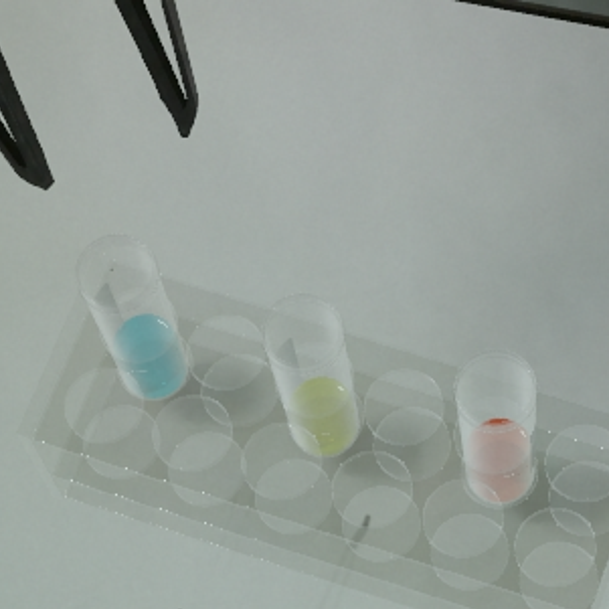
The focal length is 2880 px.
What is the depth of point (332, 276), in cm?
120.9
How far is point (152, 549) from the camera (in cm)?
116.5
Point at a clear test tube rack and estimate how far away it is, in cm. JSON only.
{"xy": [112, 421], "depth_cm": 111.0}
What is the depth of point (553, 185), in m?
1.222
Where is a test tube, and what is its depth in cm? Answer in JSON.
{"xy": [310, 385], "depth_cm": 107.8}
